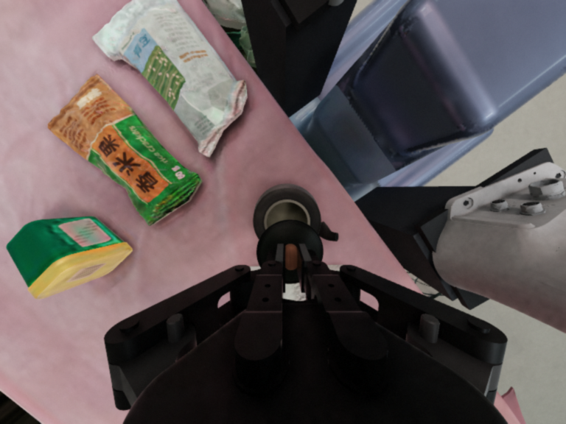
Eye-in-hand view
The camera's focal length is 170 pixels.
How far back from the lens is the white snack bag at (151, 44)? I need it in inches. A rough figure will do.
roughly 8 inches
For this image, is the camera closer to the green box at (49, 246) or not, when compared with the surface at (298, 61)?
yes
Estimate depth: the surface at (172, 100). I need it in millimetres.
roughly 232 millimetres
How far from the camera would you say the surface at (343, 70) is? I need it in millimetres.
roughly 559 millimetres
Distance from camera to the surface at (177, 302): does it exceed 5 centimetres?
yes
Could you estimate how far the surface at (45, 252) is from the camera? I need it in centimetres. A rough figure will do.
roughly 20 centimetres
